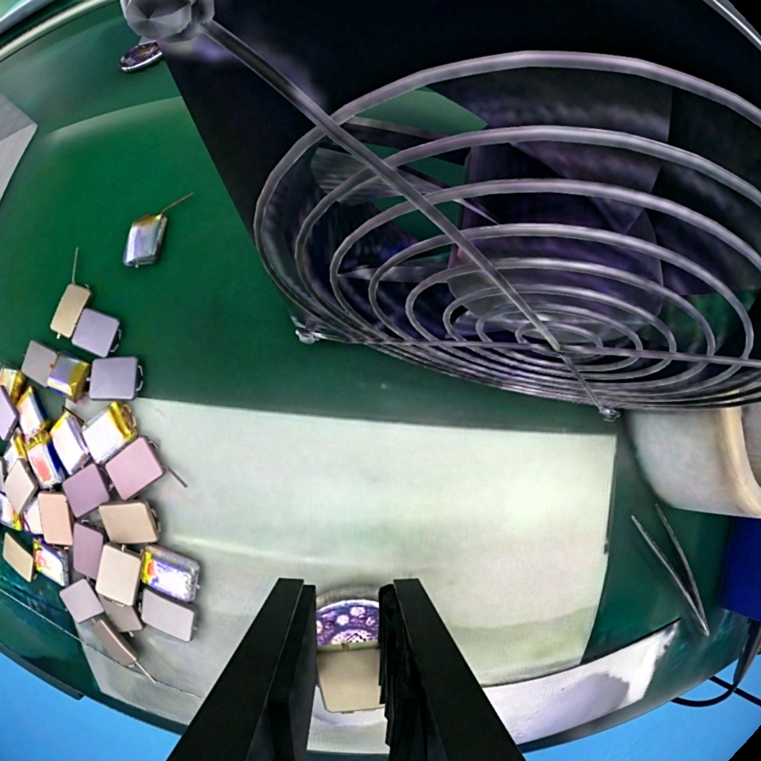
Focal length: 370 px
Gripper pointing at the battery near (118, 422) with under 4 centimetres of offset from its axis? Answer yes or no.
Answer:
No.
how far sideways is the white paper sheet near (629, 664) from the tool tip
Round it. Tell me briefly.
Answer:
I'd say 14 centimetres right.
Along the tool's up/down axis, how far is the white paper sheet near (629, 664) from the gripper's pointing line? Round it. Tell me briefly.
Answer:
A correction of 7 centimetres down.
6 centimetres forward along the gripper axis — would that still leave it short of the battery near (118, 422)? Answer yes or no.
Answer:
No.
